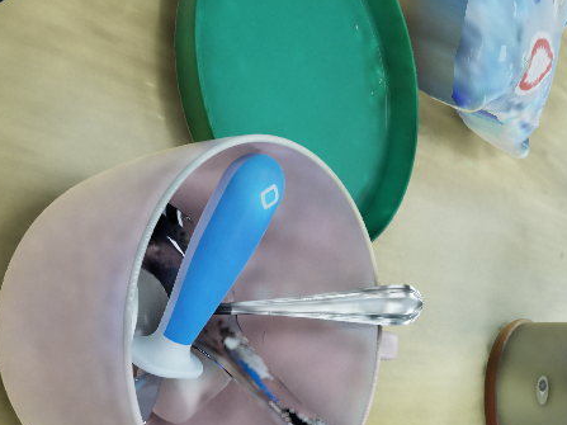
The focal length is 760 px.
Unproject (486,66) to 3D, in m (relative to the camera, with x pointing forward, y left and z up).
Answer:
(0.452, -0.121, 0.087)

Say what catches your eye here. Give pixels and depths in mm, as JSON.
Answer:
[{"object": "steel spoon", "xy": [388, 307], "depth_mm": 288}, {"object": "metal utensil", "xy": [274, 402], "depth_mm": 281}, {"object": "blue handled utensil", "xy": [237, 218], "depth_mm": 253}]

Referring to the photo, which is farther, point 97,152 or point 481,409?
point 481,409

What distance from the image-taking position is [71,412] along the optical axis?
0.714 ft

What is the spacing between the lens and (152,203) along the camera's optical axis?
0.212 meters

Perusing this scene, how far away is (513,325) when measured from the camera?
1.896 feet

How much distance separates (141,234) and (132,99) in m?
0.128

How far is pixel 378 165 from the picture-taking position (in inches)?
17.98

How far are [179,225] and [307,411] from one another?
91 millimetres

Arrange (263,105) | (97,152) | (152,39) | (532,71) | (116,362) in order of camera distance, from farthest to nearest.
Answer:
(532,71)
(263,105)
(152,39)
(97,152)
(116,362)

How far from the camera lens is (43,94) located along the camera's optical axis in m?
0.288

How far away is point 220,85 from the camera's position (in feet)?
1.166

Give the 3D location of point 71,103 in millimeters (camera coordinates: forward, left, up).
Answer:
(297, 82, 43)

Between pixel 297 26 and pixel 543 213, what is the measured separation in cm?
36.0

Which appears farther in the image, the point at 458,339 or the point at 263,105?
the point at 458,339

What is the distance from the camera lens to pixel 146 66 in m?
0.328

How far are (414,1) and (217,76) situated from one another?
18.0cm

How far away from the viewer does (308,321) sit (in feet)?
1.030
